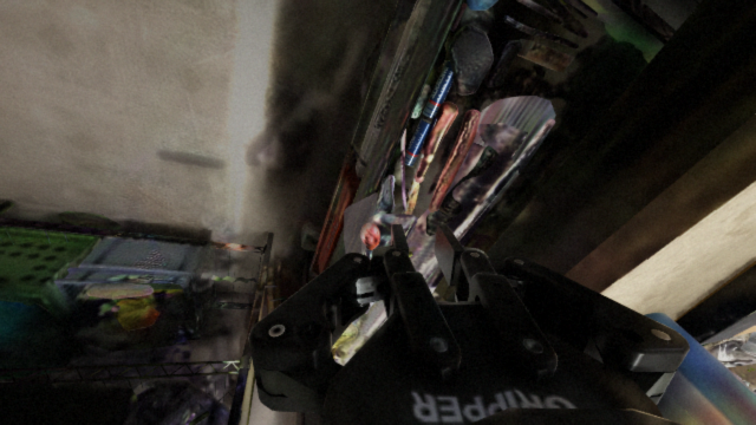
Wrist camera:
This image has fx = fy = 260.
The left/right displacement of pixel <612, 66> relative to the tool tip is 22.8 centimetres to the right.
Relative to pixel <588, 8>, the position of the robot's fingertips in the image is lower.
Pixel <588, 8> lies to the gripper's right.
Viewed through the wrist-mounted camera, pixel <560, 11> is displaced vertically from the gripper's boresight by 15.1 centimetres up.
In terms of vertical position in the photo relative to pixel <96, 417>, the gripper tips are further up.
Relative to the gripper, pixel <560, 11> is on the right.
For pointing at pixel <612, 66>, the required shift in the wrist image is up.
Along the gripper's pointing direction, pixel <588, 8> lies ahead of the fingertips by 8.9 centimetres.
